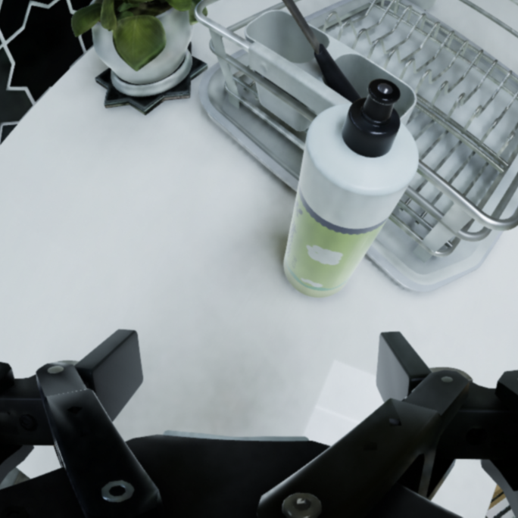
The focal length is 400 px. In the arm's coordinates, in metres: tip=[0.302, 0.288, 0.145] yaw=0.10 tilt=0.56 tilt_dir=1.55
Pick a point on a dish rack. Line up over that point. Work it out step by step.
Dish rack: pixel (444, 231)
Going straight down, the gripper lands at: (256, 383)
Gap right in the image ≈ 0.141 m
Gap up in the image ≈ 0.106 m
Image right, in the arm's axes = (cos(yaw), sin(yaw)) = (cos(0.10), sin(0.10)) = (0.995, 0.100)
Image up, in the arm's axes = (-sin(yaw), cos(yaw)) = (-0.100, 0.995)
Move = gap right * image right + gap up * image up = 0.141 * (0.995, 0.100) + 0.106 * (-0.100, 0.995) = (0.130, 0.120) m
Target = tip + move = (0.302, 0.288) + (0.130, 0.120) = (0.432, 0.408) m
Length of the move = sqrt(0.130^2 + 0.120^2) = 0.177 m
Lined up before moving (within 0.02 m)? 0.177 >= 0.02, so no
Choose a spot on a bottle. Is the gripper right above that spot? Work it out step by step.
Bottle: pixel (341, 236)
Going straight down, the gripper lands at: (256, 383)
Gap right in the image ≈ 0.047 m
Gap up in the image ≈ 0.076 m
Image right, in the arm's axes = (cos(yaw), sin(yaw)) = (cos(0.10), sin(0.10)) = (0.995, 0.100)
Image up, in the arm's axes = (-sin(yaw), cos(yaw)) = (-0.100, 0.995)
Move = gap right * image right + gap up * image up = 0.047 * (0.995, 0.100) + 0.076 * (-0.100, 0.995) = (0.039, 0.080) m
Target = tip + move = (0.302, 0.288) + (0.039, 0.080) = (0.341, 0.368) m
Length of the move = sqrt(0.039^2 + 0.080^2) = 0.089 m
Lined up (within 0.02 m)? 0.089 >= 0.02, so no
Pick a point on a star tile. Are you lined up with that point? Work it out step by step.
Star tile: pixel (176, 92)
Going straight down, the gripper lands at: (256, 383)
Gap right in the image ≈ -0.105 m
Gap up in the image ≈ 0.311 m
Image right, in the arm's axes = (cos(yaw), sin(yaw)) = (cos(0.10), sin(0.10)) = (0.995, 0.100)
Image up, in the arm's axes = (-sin(yaw), cos(yaw)) = (-0.100, 0.995)
Move = gap right * image right + gap up * image up = -0.105 * (0.995, 0.100) + 0.311 * (-0.100, 0.995) = (-0.136, 0.299) m
Target = tip + move = (0.302, 0.288) + (-0.136, 0.299) = (0.166, 0.587) m
Length of the move = sqrt((-0.136)^2 + 0.299^2) = 0.328 m
Lined up (within 0.02 m)? 0.328 >= 0.02, so no
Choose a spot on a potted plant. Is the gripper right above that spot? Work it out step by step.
Potted plant: pixel (151, 18)
Going straight down, the gripper lands at: (256, 383)
Gap right in the image ≈ -0.111 m
Gap up in the image ≈ 0.288 m
Image right, in the arm's axes = (cos(yaw), sin(yaw)) = (cos(0.10), sin(0.10)) = (0.995, 0.100)
Image up, in the arm's axes = (-sin(yaw), cos(yaw)) = (-0.100, 0.995)
Move = gap right * image right + gap up * image up = -0.111 * (0.995, 0.100) + 0.288 * (-0.100, 0.995) = (-0.139, 0.275) m
Target = tip + move = (0.302, 0.288) + (-0.139, 0.275) = (0.163, 0.563) m
Length of the move = sqrt((-0.139)^2 + 0.275^2) = 0.308 m
Lined up (within 0.02 m)? 0.308 >= 0.02, so no
